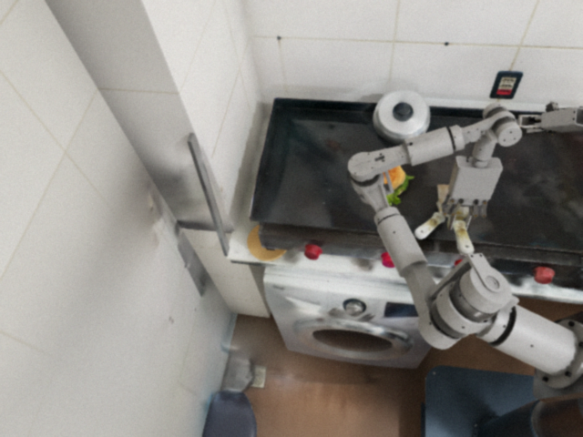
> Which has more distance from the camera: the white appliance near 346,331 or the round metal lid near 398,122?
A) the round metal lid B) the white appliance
B)
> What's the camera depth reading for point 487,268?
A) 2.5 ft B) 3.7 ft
A)
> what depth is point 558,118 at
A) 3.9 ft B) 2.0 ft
A)
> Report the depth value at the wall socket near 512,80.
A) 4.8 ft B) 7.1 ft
A)
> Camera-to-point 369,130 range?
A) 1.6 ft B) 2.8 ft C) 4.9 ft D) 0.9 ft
C)
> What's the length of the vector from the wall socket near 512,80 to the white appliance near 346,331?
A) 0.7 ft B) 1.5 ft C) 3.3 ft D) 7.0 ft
C)
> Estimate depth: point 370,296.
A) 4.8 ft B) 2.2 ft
A)
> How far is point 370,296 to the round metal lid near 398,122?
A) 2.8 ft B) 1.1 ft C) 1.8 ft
C)
